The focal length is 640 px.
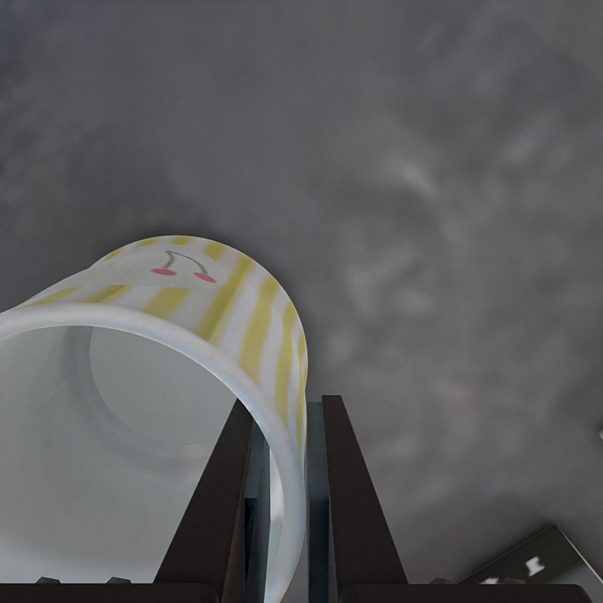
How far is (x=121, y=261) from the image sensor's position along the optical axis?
0.151 meters

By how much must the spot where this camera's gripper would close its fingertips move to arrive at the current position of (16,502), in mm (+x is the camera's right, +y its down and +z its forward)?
(-66, 14, 19)

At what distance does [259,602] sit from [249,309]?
0.063 m

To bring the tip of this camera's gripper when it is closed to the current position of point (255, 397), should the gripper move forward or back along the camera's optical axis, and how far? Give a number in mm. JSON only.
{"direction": "back", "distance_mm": 27}

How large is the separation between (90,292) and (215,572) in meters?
0.060

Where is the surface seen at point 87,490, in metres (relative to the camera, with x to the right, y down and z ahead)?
(-0.059, 0.053, 0.179)

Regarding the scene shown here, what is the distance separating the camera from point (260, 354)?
5.08 inches

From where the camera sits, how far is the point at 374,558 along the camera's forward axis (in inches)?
3.18

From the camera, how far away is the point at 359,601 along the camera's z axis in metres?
0.068

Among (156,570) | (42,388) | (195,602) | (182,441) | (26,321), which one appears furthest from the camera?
(182,441)

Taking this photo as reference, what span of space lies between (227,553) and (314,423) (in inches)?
1.70

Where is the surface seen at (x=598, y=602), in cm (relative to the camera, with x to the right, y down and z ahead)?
(9.5, 9.6, 20.7)

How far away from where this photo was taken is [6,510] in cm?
15.1

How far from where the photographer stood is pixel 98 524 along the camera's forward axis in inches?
6.71

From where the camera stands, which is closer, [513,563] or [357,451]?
[357,451]

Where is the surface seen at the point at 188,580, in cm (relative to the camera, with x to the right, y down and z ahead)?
(-1.3, 3.3, 7.7)

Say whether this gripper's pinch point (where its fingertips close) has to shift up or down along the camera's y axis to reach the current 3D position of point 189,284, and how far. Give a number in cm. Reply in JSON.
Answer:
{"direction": "up", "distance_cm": 3.8}

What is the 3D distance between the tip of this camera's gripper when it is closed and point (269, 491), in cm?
0.7

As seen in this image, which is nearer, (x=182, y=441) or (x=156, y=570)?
(x=156, y=570)

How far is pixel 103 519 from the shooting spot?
6.83 inches

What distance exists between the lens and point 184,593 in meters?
0.069

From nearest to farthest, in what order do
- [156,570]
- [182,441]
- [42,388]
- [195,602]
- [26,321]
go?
1. [195,602]
2. [26,321]
3. [156,570]
4. [42,388]
5. [182,441]

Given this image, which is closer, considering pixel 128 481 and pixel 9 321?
pixel 9 321

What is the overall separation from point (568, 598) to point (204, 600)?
39 mm

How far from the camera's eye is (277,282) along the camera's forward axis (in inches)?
7.58

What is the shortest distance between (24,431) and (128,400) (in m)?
0.042

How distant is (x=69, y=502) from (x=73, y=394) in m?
0.040
